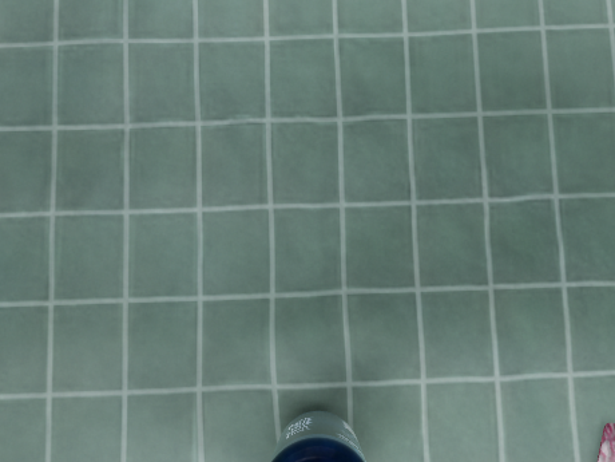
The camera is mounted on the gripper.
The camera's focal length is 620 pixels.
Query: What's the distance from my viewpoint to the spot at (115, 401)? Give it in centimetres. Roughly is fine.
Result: About 32 cm
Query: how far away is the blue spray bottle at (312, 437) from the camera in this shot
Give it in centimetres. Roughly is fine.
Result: About 22 cm
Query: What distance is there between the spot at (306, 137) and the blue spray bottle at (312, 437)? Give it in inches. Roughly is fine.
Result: About 7 in
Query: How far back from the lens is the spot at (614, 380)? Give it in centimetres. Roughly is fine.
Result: About 31 cm
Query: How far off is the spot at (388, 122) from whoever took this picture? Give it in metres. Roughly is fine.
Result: About 0.34 m
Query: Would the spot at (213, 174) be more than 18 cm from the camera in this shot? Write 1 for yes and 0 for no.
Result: 1
